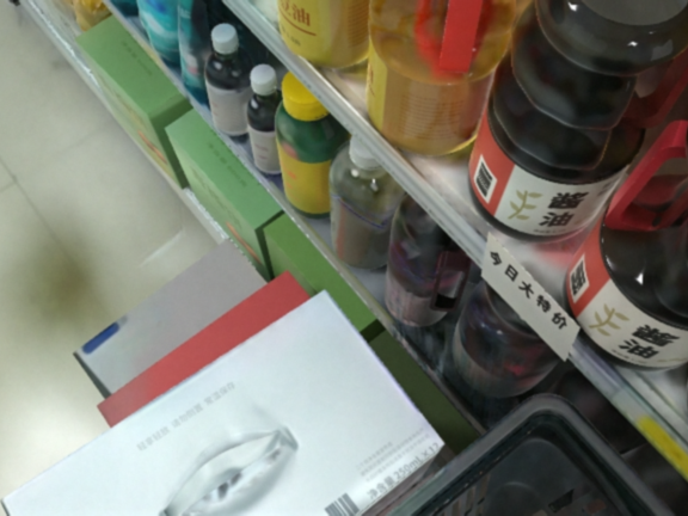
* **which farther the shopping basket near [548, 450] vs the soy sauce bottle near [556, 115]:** the shopping basket
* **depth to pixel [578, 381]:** 0.639 metres
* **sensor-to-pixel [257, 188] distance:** 1.177 metres
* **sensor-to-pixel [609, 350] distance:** 0.493 metres
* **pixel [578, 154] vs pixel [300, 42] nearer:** pixel [578, 154]
